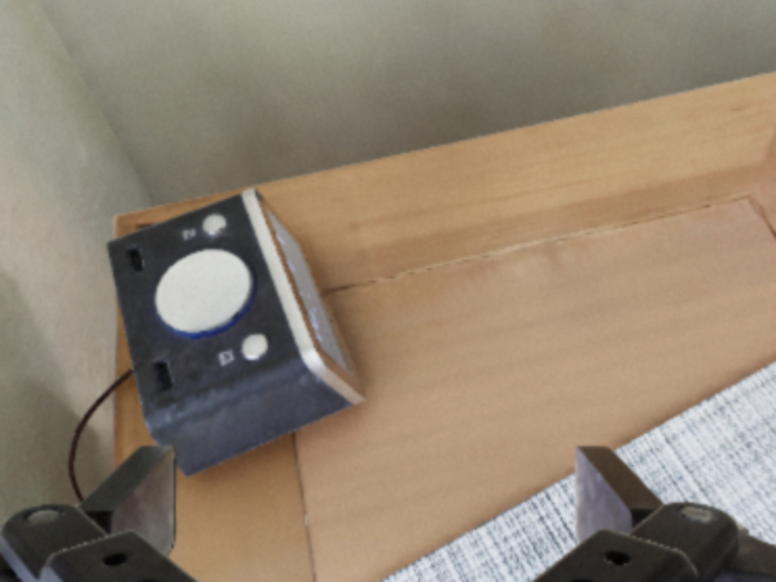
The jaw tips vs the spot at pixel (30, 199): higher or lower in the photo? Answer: The jaw tips are lower in the photo.
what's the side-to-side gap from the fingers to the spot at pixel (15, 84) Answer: 253 mm to the left, more or less.
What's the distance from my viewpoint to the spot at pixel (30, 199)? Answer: The camera is 485 mm from the spot at pixel (30, 199).
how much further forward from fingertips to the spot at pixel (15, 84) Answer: Around 333 mm to go.
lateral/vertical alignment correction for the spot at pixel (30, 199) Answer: Move the gripper 235 mm to the left and 67 mm up.
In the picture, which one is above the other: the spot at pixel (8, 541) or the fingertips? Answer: In the picture, the fingertips are above the spot at pixel (8, 541).
